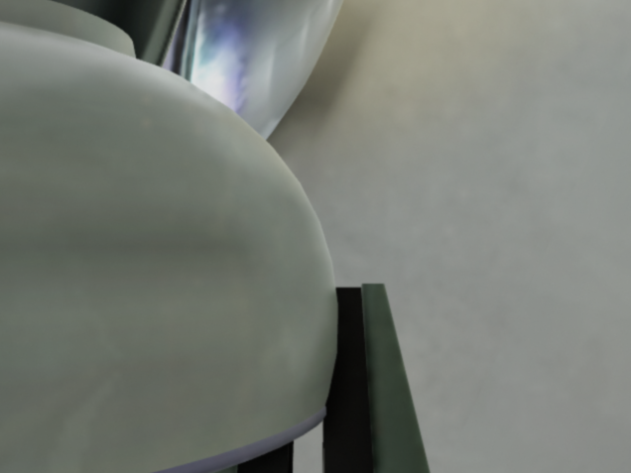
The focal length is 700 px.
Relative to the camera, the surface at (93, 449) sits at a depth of 0.074m.
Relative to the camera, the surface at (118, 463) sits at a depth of 0.076m.
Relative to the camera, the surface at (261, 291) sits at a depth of 0.093m.
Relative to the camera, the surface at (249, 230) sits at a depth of 0.094m.
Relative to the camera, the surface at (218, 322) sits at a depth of 0.085m.
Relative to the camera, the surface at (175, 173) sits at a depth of 0.088m.
